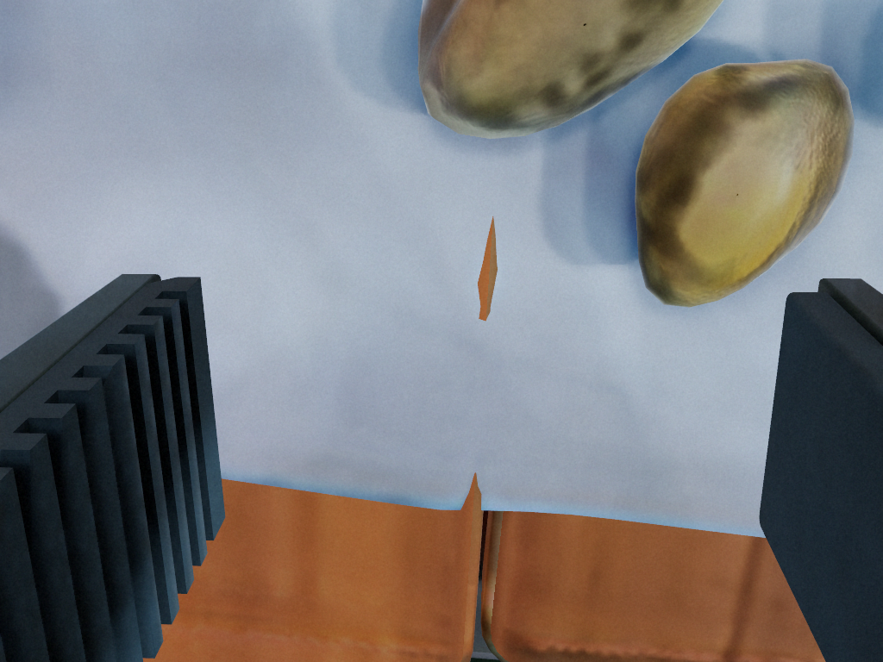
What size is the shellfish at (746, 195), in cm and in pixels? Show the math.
Physical span ≈ 3.9 cm
Edges: (739, 63), (751, 281)
Span in pixels = sqrt((751 - 739)^2 + (281 - 63)^2) = 218 px
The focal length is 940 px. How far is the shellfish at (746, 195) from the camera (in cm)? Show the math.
Distance = focal length * physical span / span in pixels = 940 * 3.9 / 218 = 16.8 cm
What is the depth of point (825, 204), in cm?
17.3
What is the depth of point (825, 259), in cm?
19.7
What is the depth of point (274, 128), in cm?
18.9
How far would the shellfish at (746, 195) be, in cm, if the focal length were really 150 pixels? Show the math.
Distance = focal length * physical span / span in pixels = 150 * 3.9 / 218 = 2.7 cm
